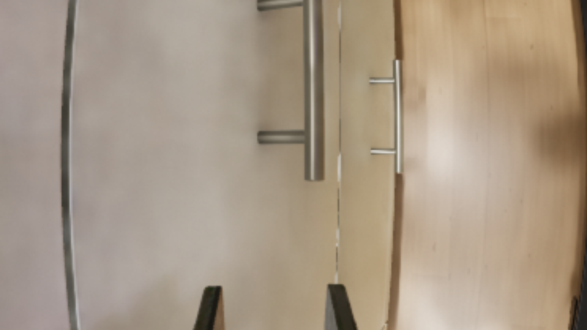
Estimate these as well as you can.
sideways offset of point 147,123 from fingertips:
Left: 4.9 centimetres
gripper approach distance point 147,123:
3.3 centimetres
